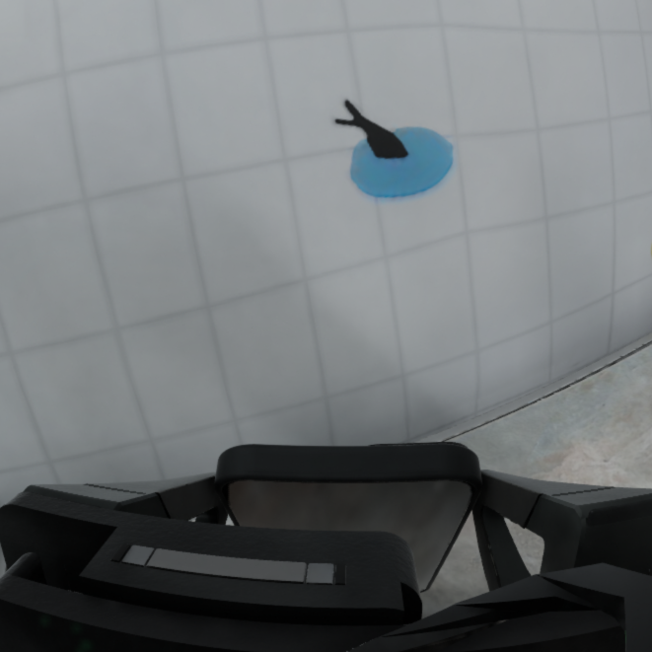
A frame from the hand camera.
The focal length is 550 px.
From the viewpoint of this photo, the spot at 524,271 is 447 mm away.
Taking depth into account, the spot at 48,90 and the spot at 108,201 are 81 mm apart.
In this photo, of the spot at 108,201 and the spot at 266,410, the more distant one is the spot at 266,410.
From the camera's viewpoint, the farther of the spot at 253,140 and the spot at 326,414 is the spot at 326,414.
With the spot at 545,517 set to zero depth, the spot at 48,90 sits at 184 mm.
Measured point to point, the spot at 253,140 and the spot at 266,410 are 195 mm apart.
